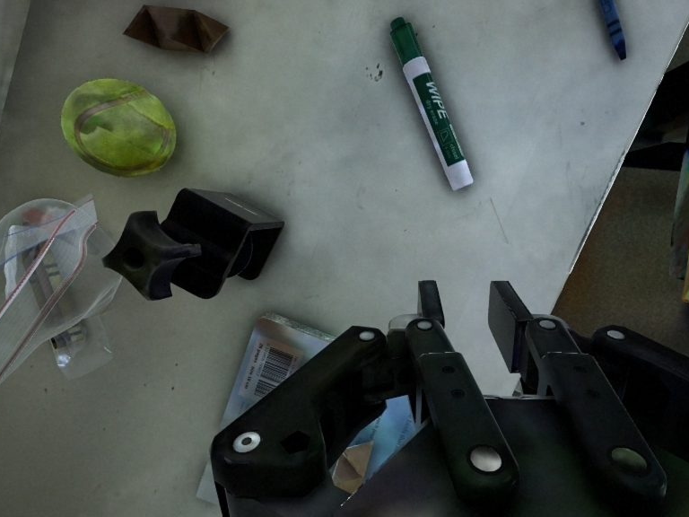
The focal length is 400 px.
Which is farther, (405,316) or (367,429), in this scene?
(367,429)

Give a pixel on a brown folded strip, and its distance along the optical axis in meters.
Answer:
[187,35], 0.286 meters

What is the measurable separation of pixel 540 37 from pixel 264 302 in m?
0.28

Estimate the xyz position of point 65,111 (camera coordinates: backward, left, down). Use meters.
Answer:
(-0.261, 0.167, -0.089)

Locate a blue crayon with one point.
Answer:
(610,14)

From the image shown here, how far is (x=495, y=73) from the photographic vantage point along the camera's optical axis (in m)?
0.27

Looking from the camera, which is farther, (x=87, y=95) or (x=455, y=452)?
(x=87, y=95)

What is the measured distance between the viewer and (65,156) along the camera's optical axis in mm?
330

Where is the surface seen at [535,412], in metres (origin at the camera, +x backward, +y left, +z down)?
(-0.088, -0.045, 0.036)

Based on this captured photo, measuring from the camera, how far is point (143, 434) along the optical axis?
349 mm

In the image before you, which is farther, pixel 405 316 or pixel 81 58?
pixel 81 58

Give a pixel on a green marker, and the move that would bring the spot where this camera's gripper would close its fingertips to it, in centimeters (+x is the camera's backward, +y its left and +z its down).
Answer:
(456,164), offset (-9.9, -2.7, -8.3)

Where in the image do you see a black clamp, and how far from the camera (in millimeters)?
(207,241), 243 millimeters

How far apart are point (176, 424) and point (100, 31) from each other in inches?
12.07

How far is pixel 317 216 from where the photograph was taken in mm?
303

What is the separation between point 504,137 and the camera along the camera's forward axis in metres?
0.27

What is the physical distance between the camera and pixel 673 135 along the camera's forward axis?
64.4 centimetres

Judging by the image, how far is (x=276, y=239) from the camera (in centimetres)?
30.6

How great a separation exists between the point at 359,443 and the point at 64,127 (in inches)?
11.39

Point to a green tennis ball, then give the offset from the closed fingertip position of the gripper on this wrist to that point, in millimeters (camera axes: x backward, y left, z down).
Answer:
(104, 131), offset (-90, 193, -95)

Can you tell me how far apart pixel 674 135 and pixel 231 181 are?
764 millimetres

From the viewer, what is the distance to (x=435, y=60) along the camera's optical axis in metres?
0.28
